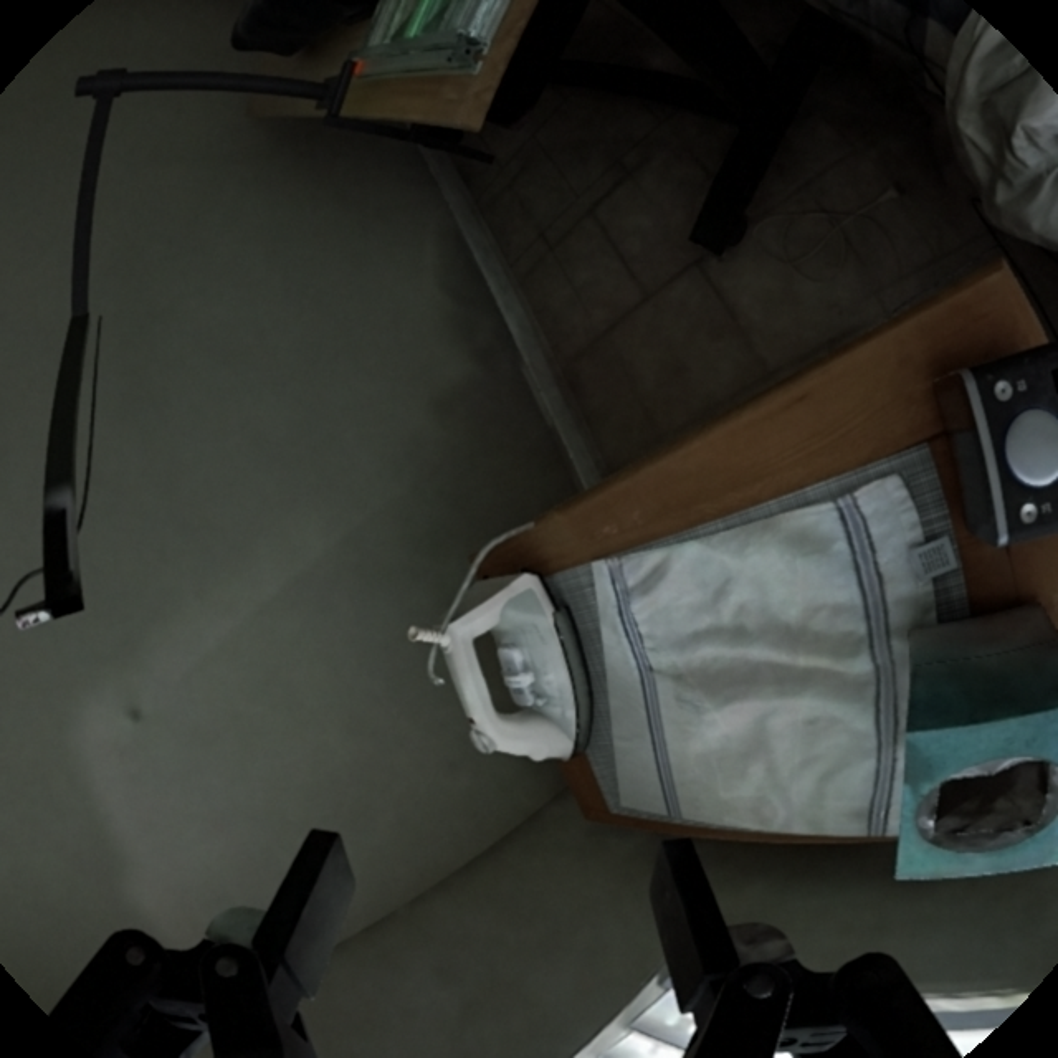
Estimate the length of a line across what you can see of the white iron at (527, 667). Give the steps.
Actual size ~ 14.5 cm
Edges: (463, 707), (579, 636)
Size in the image = sqrt((579 - 463)**2 + (707 - 636)**2) = 136 px
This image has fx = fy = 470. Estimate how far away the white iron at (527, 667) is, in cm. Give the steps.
Depth = focal length * actual size / size in the image = 470 * 14.5 / 136 = 50.1 cm
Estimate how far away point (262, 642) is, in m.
0.597
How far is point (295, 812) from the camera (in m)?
0.537
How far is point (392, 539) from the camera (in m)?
0.785
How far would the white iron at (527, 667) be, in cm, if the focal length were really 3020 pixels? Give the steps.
Depth = focal length * actual size / size in the image = 3020 * 14.5 / 136 = 322.0 cm
